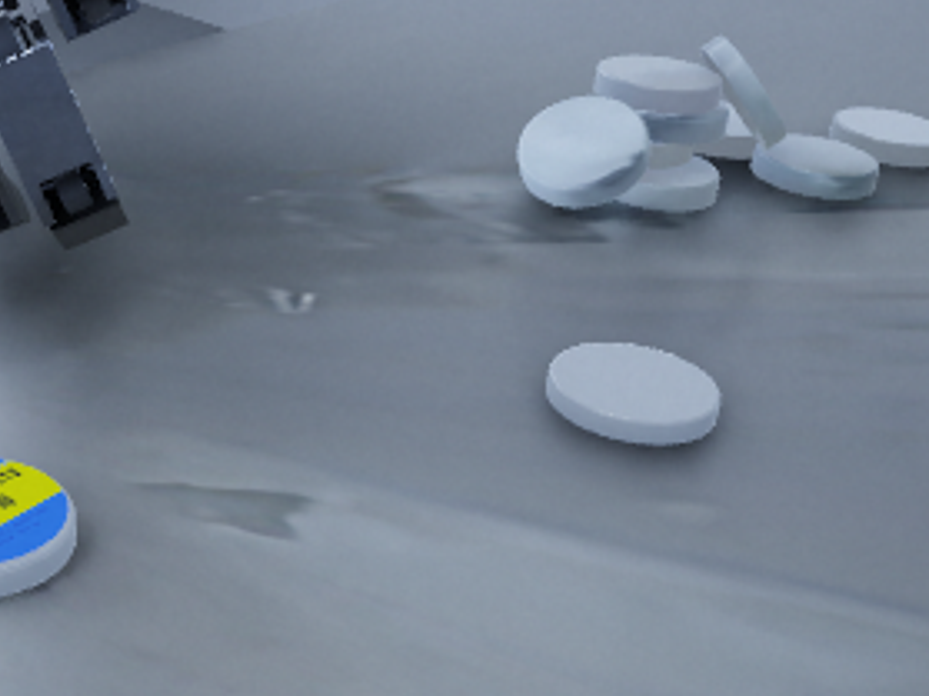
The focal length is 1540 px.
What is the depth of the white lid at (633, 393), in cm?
45.8
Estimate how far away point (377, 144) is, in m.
0.658
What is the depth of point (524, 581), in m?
0.386
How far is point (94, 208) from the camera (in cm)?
48.0
